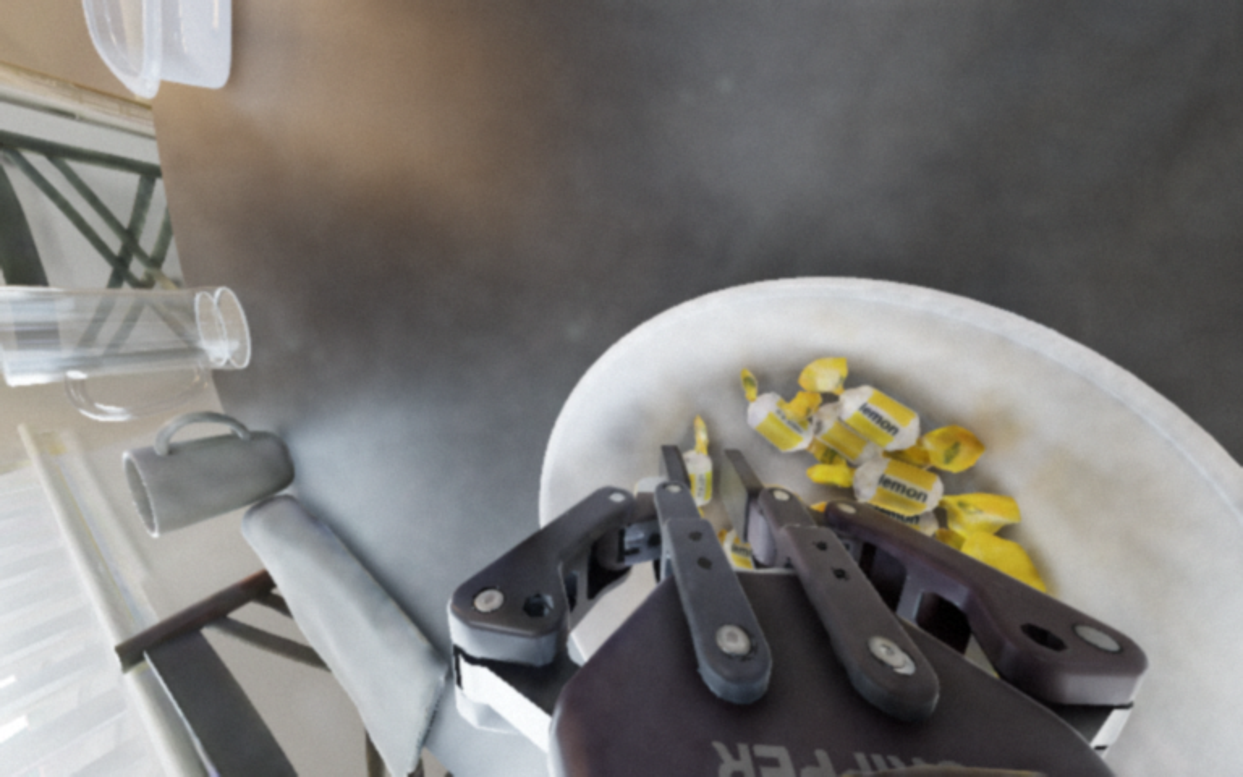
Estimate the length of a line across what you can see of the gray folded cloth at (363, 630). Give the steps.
True span: about 30.5 cm
Edge pixels: (279, 495), (428, 734)
Span in pixels = sqrt((428 - 279)^2 + (734 - 495)^2) = 282 px
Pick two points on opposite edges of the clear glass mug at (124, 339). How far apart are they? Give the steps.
True span: about 13.3 cm
Edge pixels: (124, 420), (125, 288)
Span in pixels = sqrt((125 - 124)^2 + (420 - 288)^2) = 132 px
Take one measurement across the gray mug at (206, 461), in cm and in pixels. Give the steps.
True span: about 11.2 cm
Edge pixels: (189, 412), (224, 514)
Span in pixels = sqrt((224 - 189)^2 + (514 - 412)^2) = 108 px
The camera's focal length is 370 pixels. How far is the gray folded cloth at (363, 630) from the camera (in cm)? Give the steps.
Depth = focal length * true span / span in pixels = 370 * 30.5 / 282 = 40.0 cm
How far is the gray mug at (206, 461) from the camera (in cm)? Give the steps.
Depth = focal length * true span / span in pixels = 370 * 11.2 / 108 = 38.4 cm
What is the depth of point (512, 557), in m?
0.084
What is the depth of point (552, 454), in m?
0.124
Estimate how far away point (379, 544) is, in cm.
36.9
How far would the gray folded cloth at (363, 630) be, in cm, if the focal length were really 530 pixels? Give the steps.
Depth = focal length * true span / span in pixels = 530 * 30.5 / 282 = 57.3 cm
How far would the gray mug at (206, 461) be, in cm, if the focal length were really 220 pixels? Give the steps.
Depth = focal length * true span / span in pixels = 220 * 11.2 / 108 = 22.8 cm
